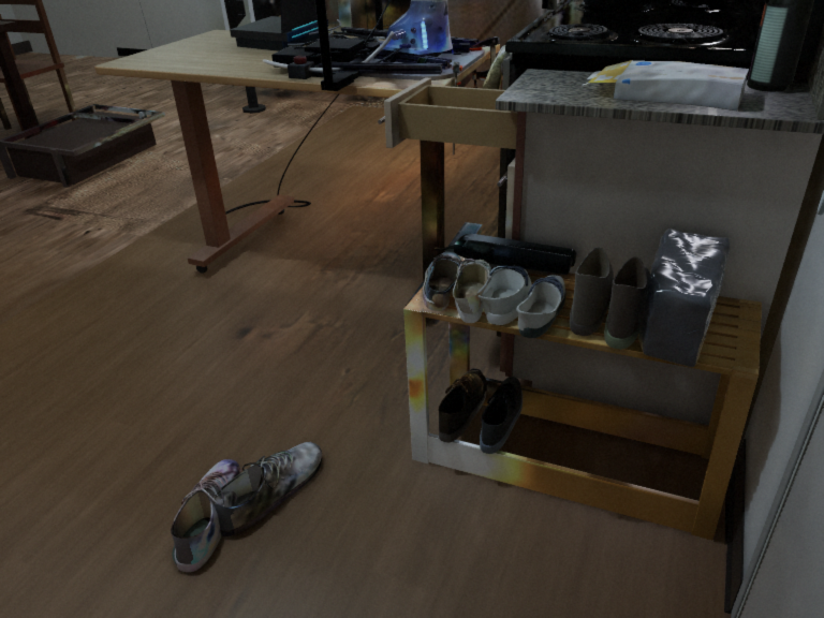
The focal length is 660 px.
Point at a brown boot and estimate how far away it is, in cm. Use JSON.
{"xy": [618, 323], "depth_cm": 127.2}
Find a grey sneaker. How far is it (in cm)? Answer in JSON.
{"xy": [284, 475], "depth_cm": 158.5}
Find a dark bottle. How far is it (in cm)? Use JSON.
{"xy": [774, 61], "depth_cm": 132.2}
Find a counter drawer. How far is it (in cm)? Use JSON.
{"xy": [473, 119], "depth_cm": 150.2}
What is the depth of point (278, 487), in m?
1.564
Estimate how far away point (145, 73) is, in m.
2.077
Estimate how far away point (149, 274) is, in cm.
258.5
